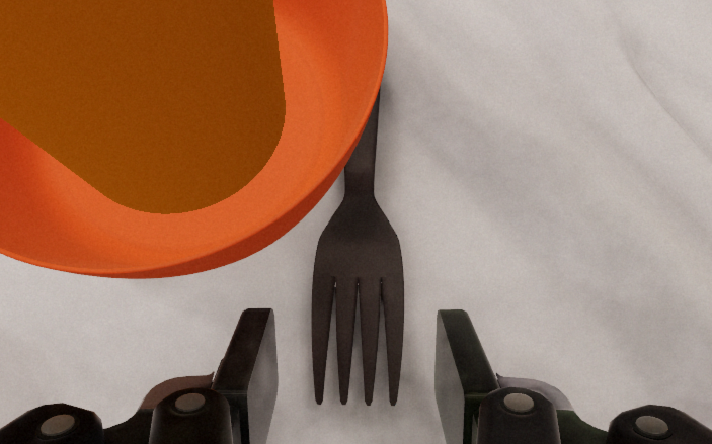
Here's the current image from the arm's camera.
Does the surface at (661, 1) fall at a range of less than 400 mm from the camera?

yep

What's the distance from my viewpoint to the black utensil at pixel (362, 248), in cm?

18.4 cm

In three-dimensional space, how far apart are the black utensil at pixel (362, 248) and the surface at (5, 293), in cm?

10.2 cm

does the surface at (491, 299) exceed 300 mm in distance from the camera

nope

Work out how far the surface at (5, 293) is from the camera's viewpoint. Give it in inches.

7.2 in

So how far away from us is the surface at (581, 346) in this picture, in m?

0.173 m

